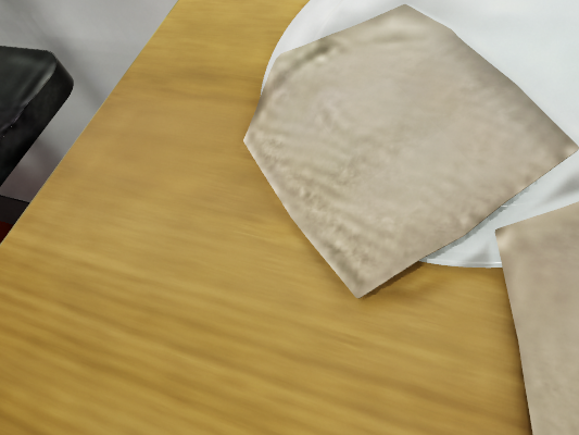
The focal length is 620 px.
Input: How much more distant than the point at <537, 251> is the point at <318, 259>? A rough figure will do.
Output: Depth difference is 3cm.
Input: I need to know: is the brown napkin @ <366, 101> nearer the camera than the point at <425, 375> is?
Output: nope
Input: Estimate depth: the point at <67, 166>. A rough figure will do.
Output: About 28cm from the camera.
Input: So how far away from us is the point at <357, 250> in this picture? A rough figure will do.
Output: Roughly 20cm from the viewpoint.
Input: Is it more than 8cm from the camera to the point at <335, 350>?
Output: yep
Input: depth from camera for the point at <20, 395>
A rough figure will do.
Output: Estimated at 22cm.
